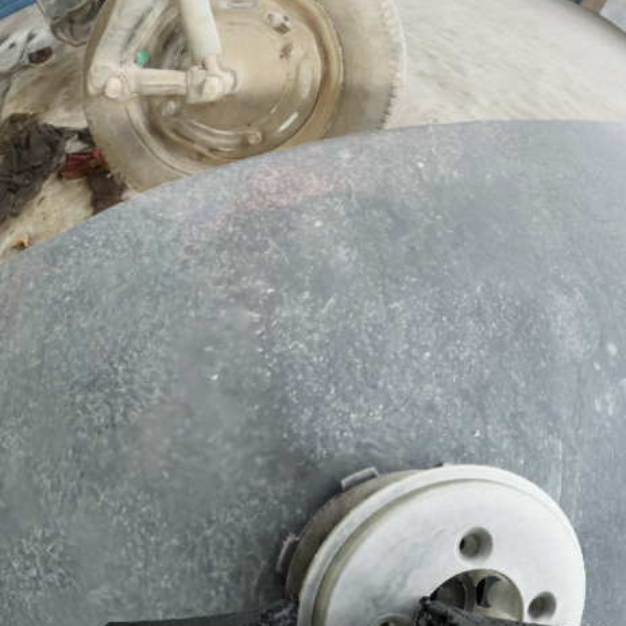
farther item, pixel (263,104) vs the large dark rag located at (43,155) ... the large dark rag located at (43,155)
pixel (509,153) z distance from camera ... 280 mm
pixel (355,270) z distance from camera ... 208 mm
